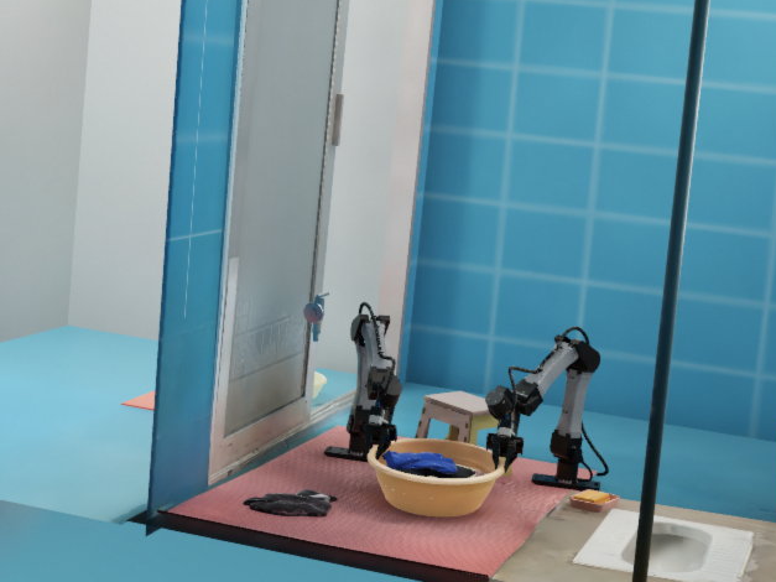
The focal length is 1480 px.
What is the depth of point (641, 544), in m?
3.33
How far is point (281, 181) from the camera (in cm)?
424.2
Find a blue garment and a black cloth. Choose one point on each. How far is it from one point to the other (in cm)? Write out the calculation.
Blue garment: pixel (417, 461), depth ≈ 397.9 cm
Black cloth: pixel (302, 499), depth ≈ 389.8 cm
Gap in the image plane ≈ 31.2 cm
Depth gap = 397.9 - 389.8 = 8.1 cm
Total distance = sqrt(gap in the image plane^2 + depth gap^2) = sqrt(31.2^2 + 8.1^2) = 32.2 cm
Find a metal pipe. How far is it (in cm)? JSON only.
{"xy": [676, 248], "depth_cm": 324.7}
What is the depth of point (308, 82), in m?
4.34
